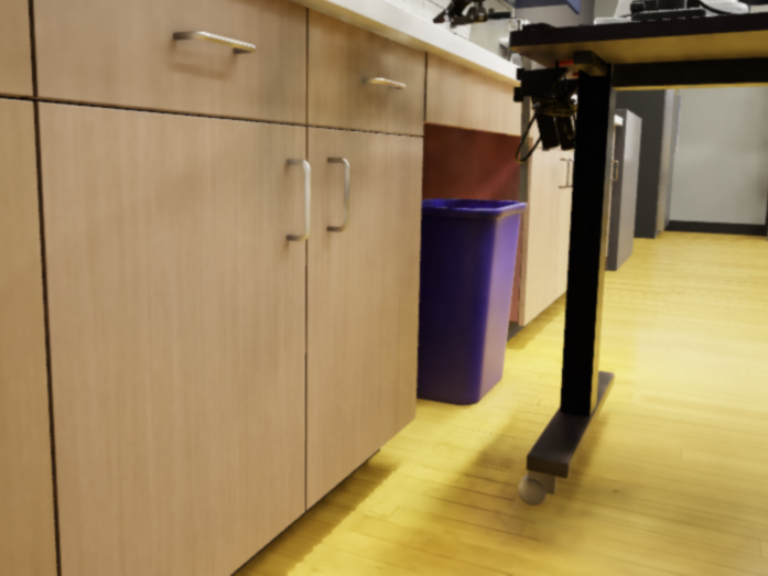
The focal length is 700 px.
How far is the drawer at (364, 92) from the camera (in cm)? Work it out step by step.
Real span ≈ 15.7 cm
Opposite edges: (363, 130), (366, 29)
Apparent span = √((366 - 363)² + (130 - 29)²) = 101 px
Depth = focal length · real span / apparent span = 700 · 15.7 / 101 = 108.8 cm
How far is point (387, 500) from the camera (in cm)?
126.5
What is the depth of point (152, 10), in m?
0.692
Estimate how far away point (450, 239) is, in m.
1.687
